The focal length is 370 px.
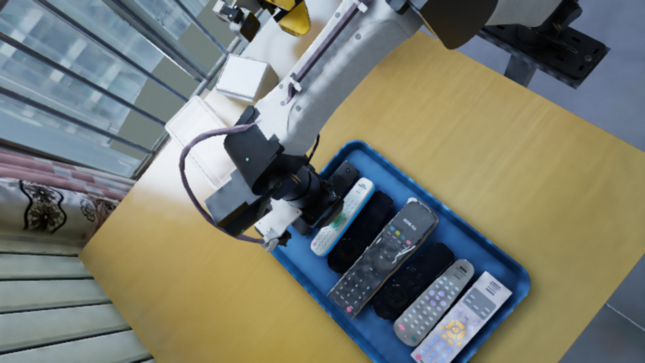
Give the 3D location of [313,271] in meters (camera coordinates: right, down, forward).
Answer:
(-0.015, 0.157, 0.648)

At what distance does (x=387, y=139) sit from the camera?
671 millimetres

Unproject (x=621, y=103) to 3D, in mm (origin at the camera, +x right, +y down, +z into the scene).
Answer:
(1017, -264, 1264)

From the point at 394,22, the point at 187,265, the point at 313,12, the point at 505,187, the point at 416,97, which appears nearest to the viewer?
the point at 394,22

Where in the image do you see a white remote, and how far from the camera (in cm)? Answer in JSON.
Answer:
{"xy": [445, 349], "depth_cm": 54.9}

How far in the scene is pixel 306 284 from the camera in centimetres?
63.4

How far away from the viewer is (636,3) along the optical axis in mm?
1326

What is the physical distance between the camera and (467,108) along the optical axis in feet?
2.11

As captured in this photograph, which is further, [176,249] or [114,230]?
[114,230]

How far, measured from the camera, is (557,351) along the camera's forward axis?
52.9 cm

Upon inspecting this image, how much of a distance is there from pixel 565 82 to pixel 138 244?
0.84 meters

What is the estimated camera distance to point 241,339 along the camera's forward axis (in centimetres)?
65.8

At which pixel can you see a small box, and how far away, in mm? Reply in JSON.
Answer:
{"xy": [240, 84], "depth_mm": 717}

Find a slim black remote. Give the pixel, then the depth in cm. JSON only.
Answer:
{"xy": [338, 260], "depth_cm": 62.5}

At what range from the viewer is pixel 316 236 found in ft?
2.13

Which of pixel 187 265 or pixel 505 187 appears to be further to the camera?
pixel 187 265

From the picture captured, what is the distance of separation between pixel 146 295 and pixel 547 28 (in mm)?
830

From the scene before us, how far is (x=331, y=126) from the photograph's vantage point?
70.7 centimetres

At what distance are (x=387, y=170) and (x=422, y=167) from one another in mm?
59

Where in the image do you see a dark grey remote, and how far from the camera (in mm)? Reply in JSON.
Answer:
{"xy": [402, 244], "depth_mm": 592}

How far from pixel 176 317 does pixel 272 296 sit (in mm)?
198
